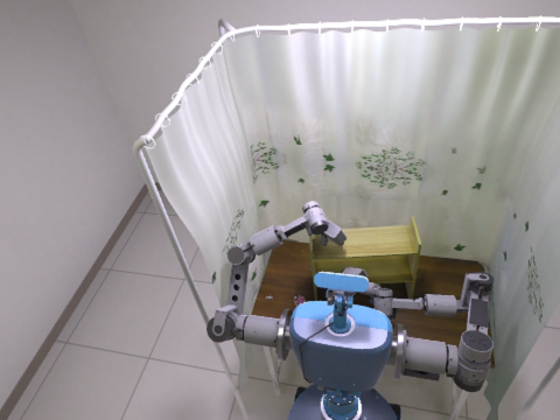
> how far apart pixel (356, 365) and pixel (182, 333)
a: 2.45m b: 3.52m c: 1.70m d: 5.06m
c
> Estimate the depth separation of pixel (28, 156) relative to pixel (356, 365).
a: 1.17m b: 0.67m c: 0.38m d: 2.06m
a
> Could you estimate how far pixel (20, 128) is from the camera?
a: 0.27m b: 2.42m c: 1.16m d: 0.56m
b
